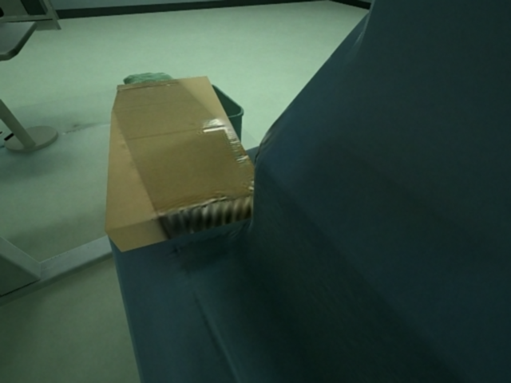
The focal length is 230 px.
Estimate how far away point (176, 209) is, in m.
0.261
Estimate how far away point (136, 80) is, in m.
0.831
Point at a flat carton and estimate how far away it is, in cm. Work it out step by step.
Location: (172, 178)
Opposite edges: (107, 169), (247, 155)
Size in pixels = √((247 - 107)² + (169 - 155)²) = 141 px
Real size ≈ 19.0 cm
Distance from the camera = focal length × real size / size in pixels = 230 × 19.0 / 141 = 31.0 cm
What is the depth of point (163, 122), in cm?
39.5
